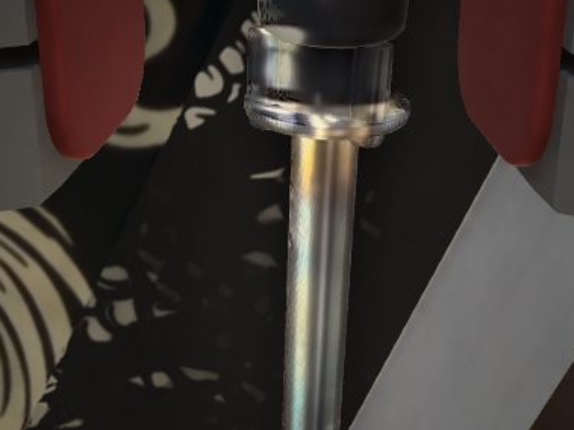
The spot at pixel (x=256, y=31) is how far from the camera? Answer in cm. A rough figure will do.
15

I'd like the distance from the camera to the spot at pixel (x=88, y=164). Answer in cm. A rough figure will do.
18

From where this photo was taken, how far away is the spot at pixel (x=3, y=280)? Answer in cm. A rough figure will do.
20

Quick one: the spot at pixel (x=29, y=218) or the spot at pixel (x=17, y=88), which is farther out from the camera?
spot at pixel (x=29, y=218)

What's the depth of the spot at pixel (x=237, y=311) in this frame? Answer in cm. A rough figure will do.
20

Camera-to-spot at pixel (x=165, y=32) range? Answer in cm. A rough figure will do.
17

